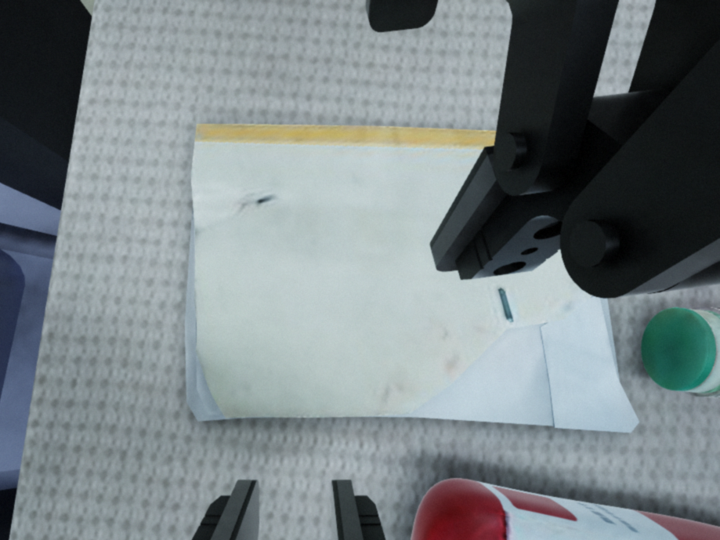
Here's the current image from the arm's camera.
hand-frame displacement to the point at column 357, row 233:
right by 1.1 inches, then up by 4.0 inches, then forward by 2.3 inches
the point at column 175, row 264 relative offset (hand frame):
left by 2.5 inches, then up by 3.5 inches, then forward by 2.7 inches
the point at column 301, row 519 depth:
6.9 inches
